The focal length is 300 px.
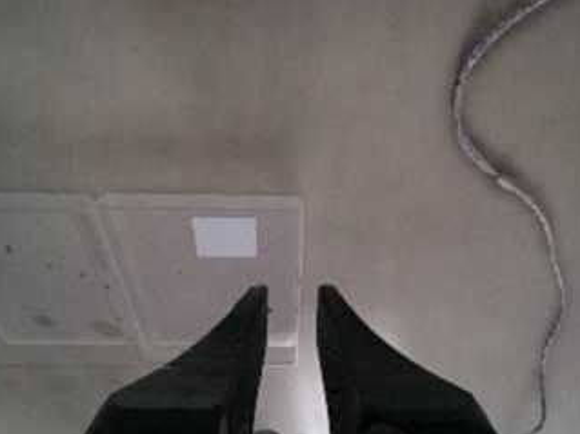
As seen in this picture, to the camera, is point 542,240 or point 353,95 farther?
point 542,240

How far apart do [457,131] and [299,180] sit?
6.8 centimetres

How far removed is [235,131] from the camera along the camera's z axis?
12.5cm

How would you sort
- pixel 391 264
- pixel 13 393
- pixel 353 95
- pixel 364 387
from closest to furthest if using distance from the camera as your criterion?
1. pixel 364 387
2. pixel 353 95
3. pixel 391 264
4. pixel 13 393

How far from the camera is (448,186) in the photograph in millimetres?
136

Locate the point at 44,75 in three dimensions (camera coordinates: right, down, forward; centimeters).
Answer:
(-9.0, -5.3, 11.6)

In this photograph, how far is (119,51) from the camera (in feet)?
0.364

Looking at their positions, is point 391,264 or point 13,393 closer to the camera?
point 391,264

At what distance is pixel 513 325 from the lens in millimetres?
185

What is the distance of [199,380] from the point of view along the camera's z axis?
0.061m

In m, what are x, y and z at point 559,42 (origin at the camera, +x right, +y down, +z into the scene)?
(0.098, -0.063, 0.106)

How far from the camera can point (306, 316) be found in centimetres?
18.3

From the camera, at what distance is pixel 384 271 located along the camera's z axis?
6.43 inches

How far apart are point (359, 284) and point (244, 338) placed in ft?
0.336

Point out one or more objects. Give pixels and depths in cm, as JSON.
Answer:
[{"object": "cable", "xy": [502, 177], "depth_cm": 12.7}]

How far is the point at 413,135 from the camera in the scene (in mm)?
124

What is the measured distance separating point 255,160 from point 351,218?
54 mm
